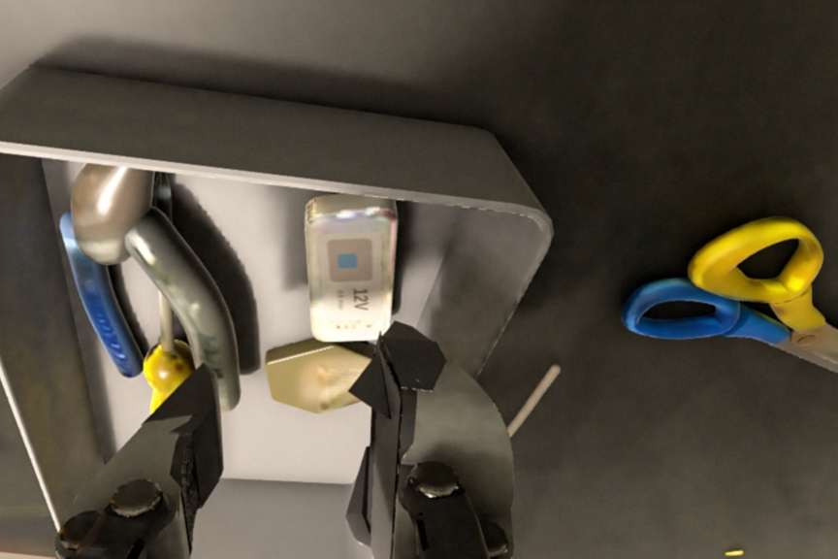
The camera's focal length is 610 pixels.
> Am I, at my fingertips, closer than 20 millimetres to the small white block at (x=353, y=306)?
no
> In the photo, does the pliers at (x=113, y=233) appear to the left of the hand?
yes
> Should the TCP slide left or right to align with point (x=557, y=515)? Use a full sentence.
With respect to the fingers, point (x=557, y=515) is located on the right.
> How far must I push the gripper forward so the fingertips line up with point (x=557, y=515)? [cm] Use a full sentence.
Counting only the direction the gripper points, point (x=557, y=515) is ahead of the jaw tips by 12 centimetres.
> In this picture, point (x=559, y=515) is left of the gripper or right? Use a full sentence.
In the photo, point (x=559, y=515) is found to the right of the gripper.
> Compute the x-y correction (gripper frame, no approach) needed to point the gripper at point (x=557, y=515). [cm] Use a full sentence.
The sideways and vertical offset from the gripper's axis to point (x=557, y=515) is 13 centimetres to the right and 17 centimetres down.
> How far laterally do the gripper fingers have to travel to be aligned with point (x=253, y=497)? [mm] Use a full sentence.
In the left-right direction, point (x=253, y=497) is displaced from the claw by 28 millimetres to the left.
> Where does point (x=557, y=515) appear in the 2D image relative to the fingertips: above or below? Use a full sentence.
Point (x=557, y=515) appears below the fingertips in the 2D image.
